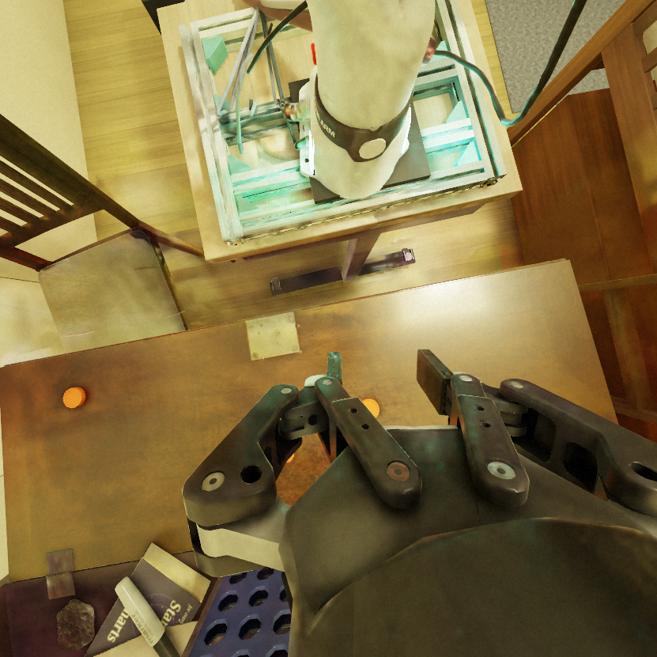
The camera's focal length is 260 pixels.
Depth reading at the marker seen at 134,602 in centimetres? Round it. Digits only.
38

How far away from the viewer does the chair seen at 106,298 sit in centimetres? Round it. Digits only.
75

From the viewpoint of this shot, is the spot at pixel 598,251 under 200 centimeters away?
Yep.

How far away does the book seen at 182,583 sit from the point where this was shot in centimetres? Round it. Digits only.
40

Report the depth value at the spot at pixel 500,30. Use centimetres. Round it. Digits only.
117

